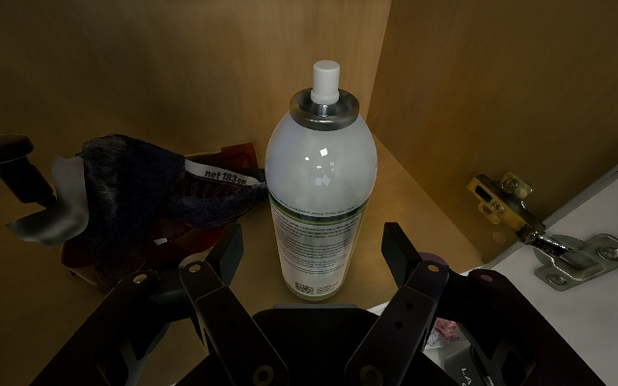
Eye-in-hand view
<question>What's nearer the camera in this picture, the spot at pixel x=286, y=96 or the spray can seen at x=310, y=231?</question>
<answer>the spray can seen at x=310, y=231</answer>
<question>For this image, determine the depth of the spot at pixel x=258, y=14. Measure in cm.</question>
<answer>approximately 26 cm</answer>
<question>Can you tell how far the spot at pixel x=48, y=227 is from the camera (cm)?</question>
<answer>approximately 17 cm</answer>
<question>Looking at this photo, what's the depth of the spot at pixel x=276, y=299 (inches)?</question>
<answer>approximately 9 in</answer>
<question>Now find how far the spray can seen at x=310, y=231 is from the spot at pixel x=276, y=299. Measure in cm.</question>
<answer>approximately 12 cm</answer>
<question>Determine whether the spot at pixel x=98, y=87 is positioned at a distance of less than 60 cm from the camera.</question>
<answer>yep</answer>
